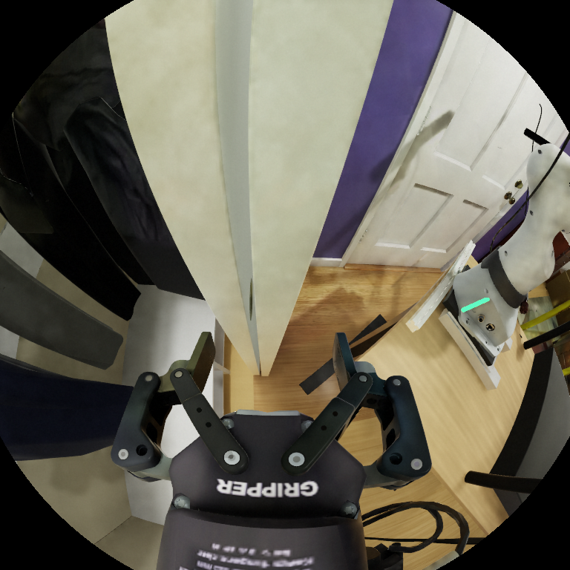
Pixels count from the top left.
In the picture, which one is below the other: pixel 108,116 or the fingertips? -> the fingertips
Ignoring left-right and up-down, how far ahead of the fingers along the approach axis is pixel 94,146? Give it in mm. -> about 135 mm
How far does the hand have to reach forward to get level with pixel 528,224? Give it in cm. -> about 9.6 cm
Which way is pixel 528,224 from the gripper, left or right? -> right
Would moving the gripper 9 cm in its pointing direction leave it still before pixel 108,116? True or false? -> true
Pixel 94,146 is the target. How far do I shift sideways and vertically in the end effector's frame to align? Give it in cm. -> 26.9 cm left, 19.6 cm up
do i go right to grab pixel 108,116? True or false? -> false
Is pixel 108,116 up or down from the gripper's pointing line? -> up
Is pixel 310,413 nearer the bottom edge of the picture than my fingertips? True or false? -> true
